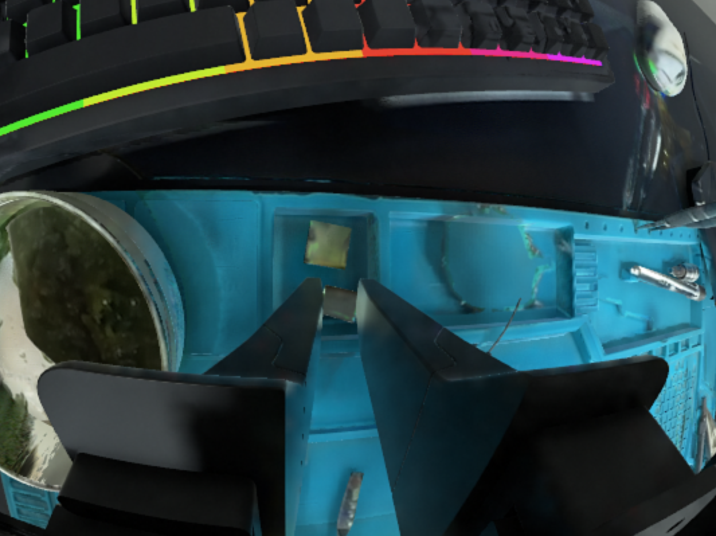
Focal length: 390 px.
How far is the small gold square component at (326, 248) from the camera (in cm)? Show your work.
Physical size: about 1.5 cm
Endpoints: (323, 267), (331, 224)
Size in pixels = sqrt((331 - 323)^2 + (267 - 224)^2) = 44 px
Depth = focal length * physical size / size in pixels = 390 * 1.5 / 44 = 13.3 cm
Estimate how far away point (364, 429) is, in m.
0.128
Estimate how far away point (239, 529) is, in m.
0.034
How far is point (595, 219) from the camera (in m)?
0.147
